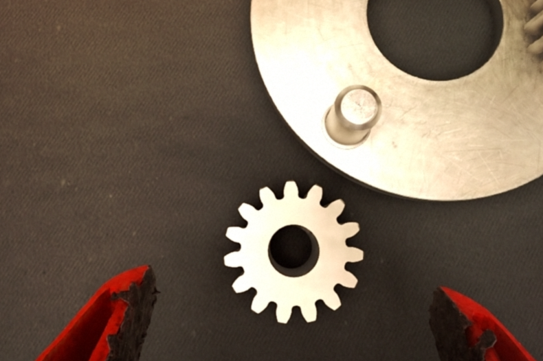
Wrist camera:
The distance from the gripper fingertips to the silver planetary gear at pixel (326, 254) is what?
About 31 mm straight-line.
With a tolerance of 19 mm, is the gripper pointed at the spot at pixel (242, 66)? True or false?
False
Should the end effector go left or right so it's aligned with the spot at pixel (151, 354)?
Left for the spot at pixel (151, 354).
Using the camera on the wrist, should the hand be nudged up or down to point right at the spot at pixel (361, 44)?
Up from the camera's view.
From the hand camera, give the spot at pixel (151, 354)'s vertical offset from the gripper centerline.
It's 49 mm down.
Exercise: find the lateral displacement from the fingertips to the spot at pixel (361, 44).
Should be 24 mm right.
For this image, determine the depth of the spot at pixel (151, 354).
151 mm.
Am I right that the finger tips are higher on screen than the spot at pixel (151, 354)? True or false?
True.
